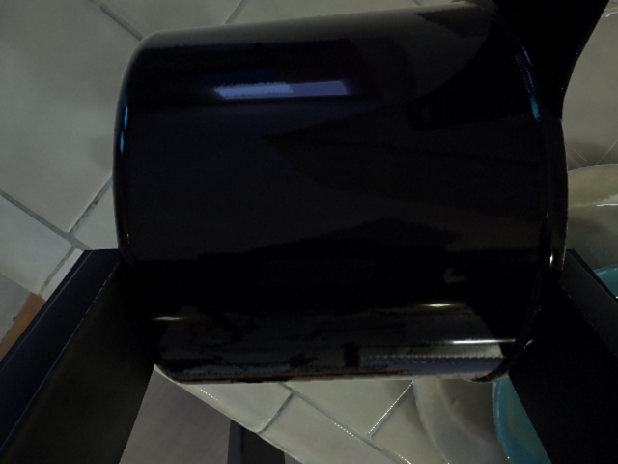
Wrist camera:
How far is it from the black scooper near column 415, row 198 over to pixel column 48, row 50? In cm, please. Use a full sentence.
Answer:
Measured in 3D, the distance from the black scooper near column 415, row 198 to pixel column 48, row 50 is 23.9 centimeters.
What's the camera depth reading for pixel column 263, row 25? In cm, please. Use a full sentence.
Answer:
The distance between the lens and pixel column 263, row 25 is 7.0 centimeters.
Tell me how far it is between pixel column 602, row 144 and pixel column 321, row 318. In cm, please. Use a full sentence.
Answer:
The segment joining pixel column 602, row 144 and pixel column 321, row 318 has a length of 28.0 centimeters.
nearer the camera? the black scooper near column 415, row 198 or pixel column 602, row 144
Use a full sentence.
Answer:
Of the black scooper near column 415, row 198 and pixel column 602, row 144, the shallower in depth is the black scooper near column 415, row 198.
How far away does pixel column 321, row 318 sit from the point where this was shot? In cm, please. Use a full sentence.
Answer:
The photo places pixel column 321, row 318 at a depth of 6.2 centimeters.
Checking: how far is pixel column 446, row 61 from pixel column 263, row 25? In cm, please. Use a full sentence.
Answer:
The distance from pixel column 446, row 61 to pixel column 263, row 25 is 3.0 centimeters.
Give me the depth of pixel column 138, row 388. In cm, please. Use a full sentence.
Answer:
The distance between the lens and pixel column 138, row 388 is 6.6 centimeters.
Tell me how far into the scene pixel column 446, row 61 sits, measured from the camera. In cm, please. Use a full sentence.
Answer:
Pixel column 446, row 61 sits 6.1 centimeters from the camera.
